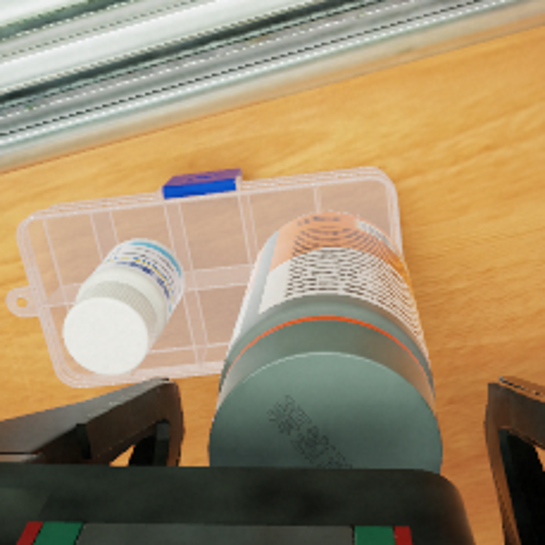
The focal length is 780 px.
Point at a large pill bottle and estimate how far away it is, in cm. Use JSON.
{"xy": [365, 286], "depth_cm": 19.1}
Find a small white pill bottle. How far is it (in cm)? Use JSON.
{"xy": [132, 270], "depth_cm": 22.8}
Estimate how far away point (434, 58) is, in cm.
25.5
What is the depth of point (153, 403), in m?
0.151
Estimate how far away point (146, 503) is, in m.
0.087
